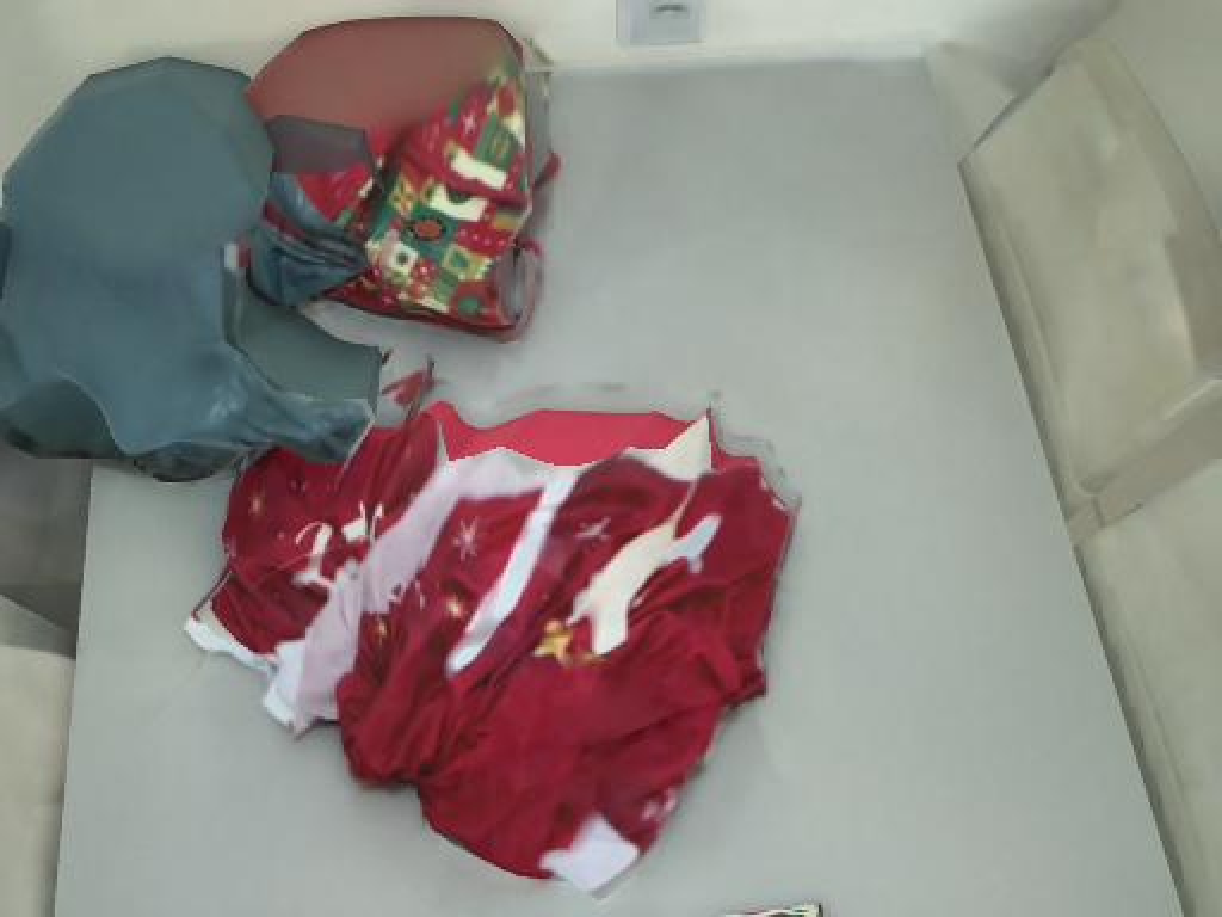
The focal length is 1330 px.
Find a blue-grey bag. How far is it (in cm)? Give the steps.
Pixel: (187, 251)
Edge pixels: (10, 255), (350, 284)
Size in pixels = √((350 - 10)² + (284 - 255)²) = 341 px
Real size ≈ 35.7 cm
Depth = focal length × real size / size in pixels = 1330 × 35.7 / 341 = 139.2 cm
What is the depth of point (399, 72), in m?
1.52
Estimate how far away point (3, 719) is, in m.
1.17
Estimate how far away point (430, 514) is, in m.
1.22
